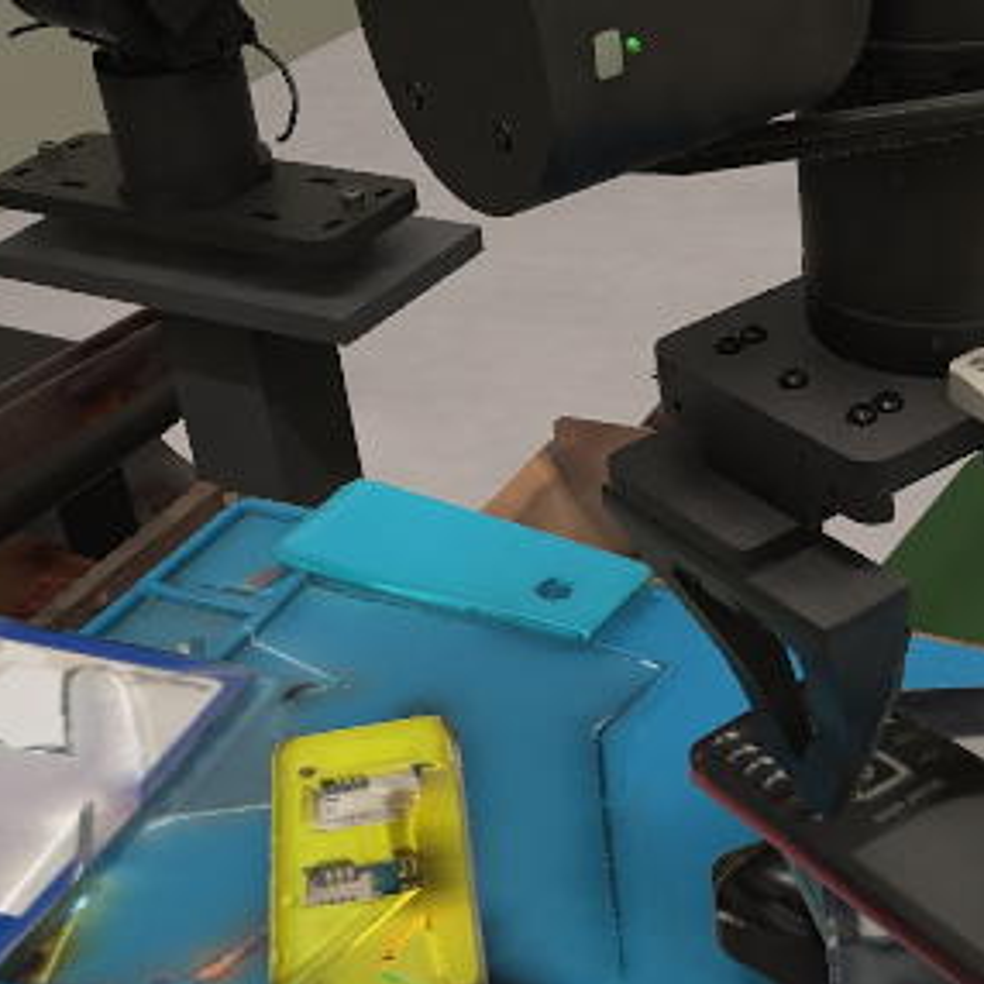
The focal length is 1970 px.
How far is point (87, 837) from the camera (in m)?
0.565
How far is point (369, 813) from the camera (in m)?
0.563
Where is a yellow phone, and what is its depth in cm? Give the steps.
Position in the image: (387, 885)
Edge pixels: (268, 892), (474, 867)
Size in the image = √((474 - 268)² + (892 - 867)²) = 208 px
Actual size ≈ 5.6 cm
Distance = focal length × actual size / size in the image = 1970 × 5.6 / 208 = 53.0 cm
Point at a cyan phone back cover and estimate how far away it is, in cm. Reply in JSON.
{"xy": [500, 569], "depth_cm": 66.7}
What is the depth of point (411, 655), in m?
0.642
